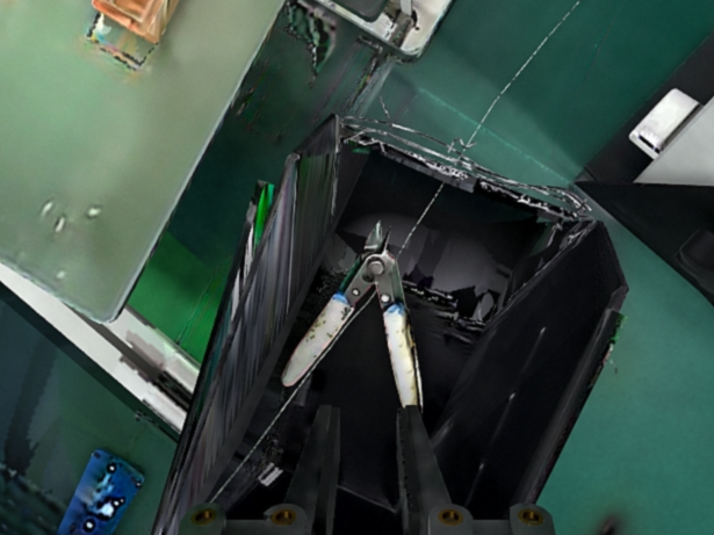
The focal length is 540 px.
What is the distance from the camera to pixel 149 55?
17.2 cm

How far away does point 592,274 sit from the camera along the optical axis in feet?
0.640

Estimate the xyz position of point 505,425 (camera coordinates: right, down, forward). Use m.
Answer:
(0.060, 0.064, 0.217)

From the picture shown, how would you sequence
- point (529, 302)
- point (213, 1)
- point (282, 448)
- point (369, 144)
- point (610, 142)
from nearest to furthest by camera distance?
point (213, 1) → point (369, 144) → point (529, 302) → point (610, 142) → point (282, 448)

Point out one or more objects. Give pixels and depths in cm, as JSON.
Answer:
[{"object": "white handled cutter", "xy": [377, 261], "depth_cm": 25.1}]

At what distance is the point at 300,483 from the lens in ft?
0.501

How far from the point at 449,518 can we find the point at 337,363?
0.177 meters

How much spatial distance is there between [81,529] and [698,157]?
14.98 inches

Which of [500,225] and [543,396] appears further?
[500,225]

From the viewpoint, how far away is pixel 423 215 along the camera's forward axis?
279 mm

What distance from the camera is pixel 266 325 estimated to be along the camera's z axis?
0.728ft

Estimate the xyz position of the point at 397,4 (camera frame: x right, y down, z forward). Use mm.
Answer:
(21, -138, 282)

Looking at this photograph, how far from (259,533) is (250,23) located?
0.473 ft

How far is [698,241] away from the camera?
0.580ft

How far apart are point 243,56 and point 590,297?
14.2 cm

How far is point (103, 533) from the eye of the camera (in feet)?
1.103

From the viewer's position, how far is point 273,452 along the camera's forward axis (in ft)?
1.038

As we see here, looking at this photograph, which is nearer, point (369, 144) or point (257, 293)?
point (257, 293)
